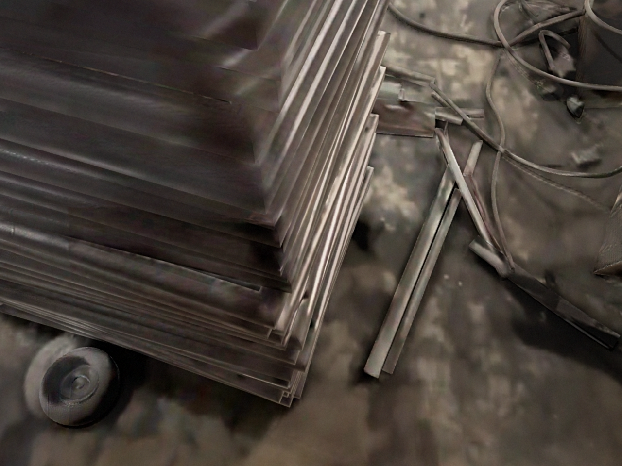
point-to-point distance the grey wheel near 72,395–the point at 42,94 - 18.7 inches
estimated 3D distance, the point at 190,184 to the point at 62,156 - 3.2 inches
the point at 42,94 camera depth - 9.0 inches
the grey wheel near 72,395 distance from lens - 23.7 inches
